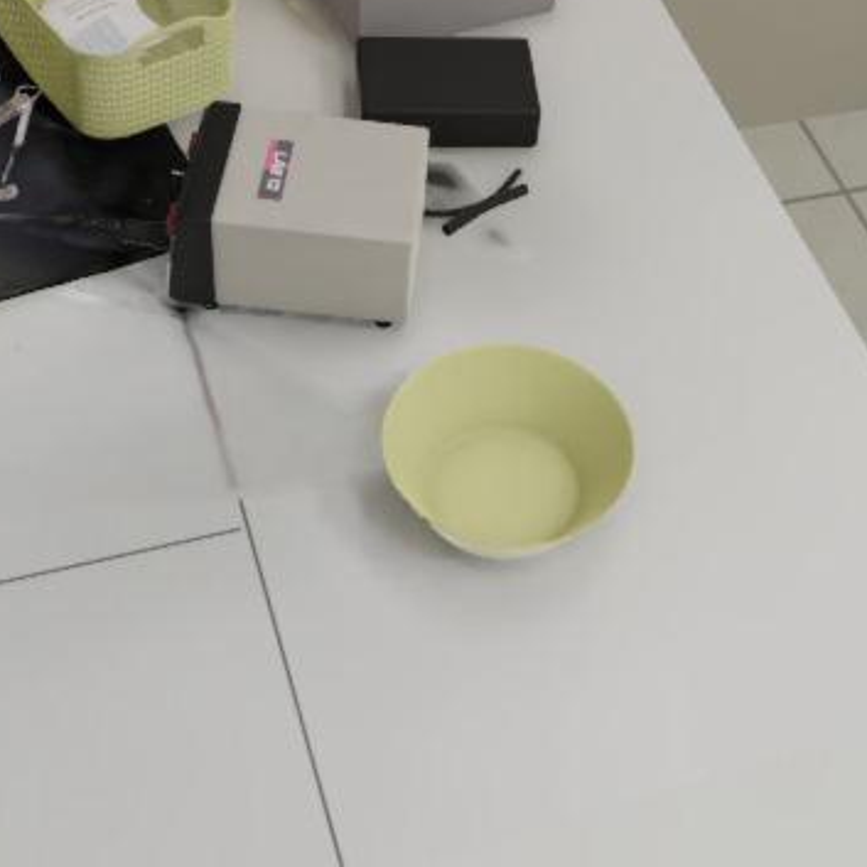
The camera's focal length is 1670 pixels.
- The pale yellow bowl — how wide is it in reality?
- 13.4 centimeters
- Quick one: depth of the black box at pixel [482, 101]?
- 112.1 centimeters
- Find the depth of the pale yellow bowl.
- 96.6 centimeters
